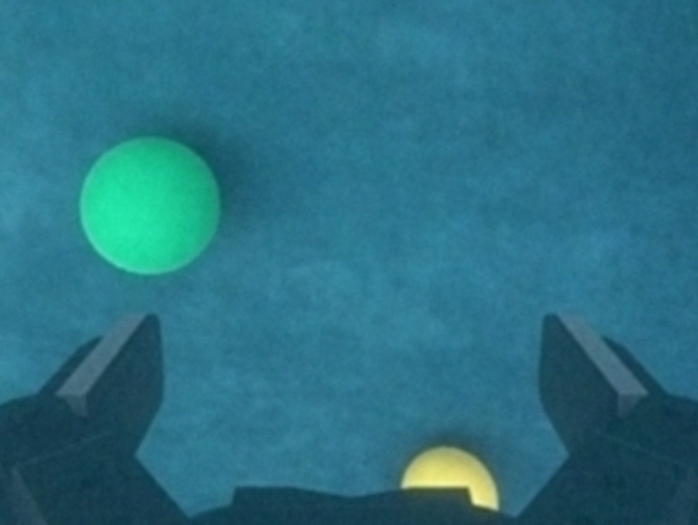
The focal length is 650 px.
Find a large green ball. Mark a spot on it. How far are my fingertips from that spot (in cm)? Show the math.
Where the fingertips would meet: pixel (351, 342), depth: about 15.2 cm
Large green ball: pixel (170, 193), depth: about 27.8 cm
Forward = object depth - fingertip depth = 27.8 - 15.2 = 12.6 cm
Right of the fingertips: about -7.7 cm
Down from the fingertips: about -3.6 cm
Distance = sqrt(forward^2 + right^2 + down^2) = sqrt(12.6^2 + (-7.7)^2 + (-3.6)^2) = 15.2 cm
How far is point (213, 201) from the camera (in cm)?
29.6
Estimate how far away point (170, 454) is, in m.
0.366
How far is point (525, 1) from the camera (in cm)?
31.3
